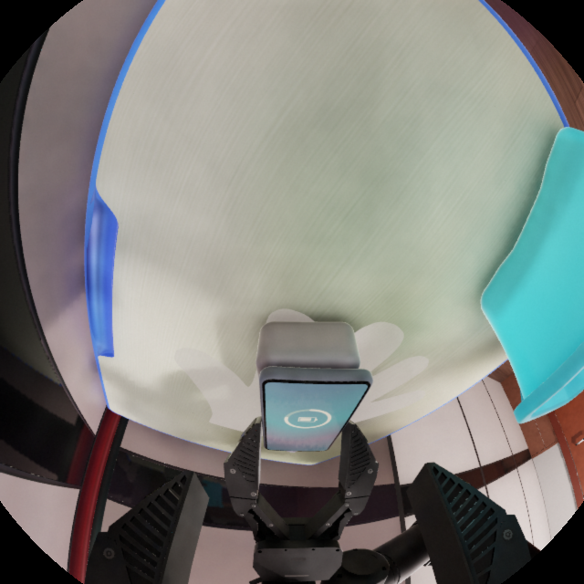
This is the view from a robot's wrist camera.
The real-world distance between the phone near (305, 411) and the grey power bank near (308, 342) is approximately 5.6 centimeters.
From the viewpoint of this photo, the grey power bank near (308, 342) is 15.6 centimeters away.
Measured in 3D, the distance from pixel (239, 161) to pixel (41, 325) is 17.5 centimeters.
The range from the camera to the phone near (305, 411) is 16.6 centimeters.
